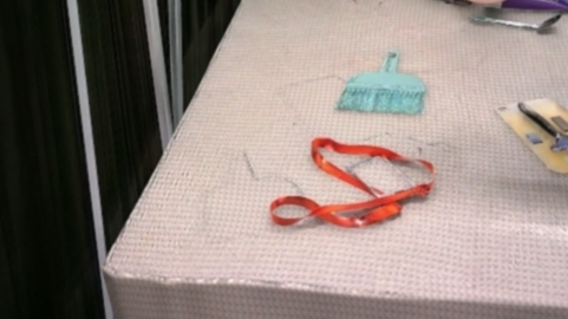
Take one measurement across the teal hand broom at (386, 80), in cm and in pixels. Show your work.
Real size ≈ 11.0 cm
Opposite edges: (348, 79), (423, 82)
Apparent size = √((423 − 348)² + (82 − 79)²) = 75 px
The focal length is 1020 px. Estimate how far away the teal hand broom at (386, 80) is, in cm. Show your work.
Depth = focal length × real size ÷ apparent size = 1020 × 11.0 ÷ 75 = 149.6 cm
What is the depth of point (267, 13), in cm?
174.3
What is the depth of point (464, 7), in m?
1.727
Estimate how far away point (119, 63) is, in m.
1.402
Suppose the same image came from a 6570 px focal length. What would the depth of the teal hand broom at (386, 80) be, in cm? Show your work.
Depth = focal length × real size ÷ apparent size = 6570 × 11.0 ÷ 75 = 963.6 cm
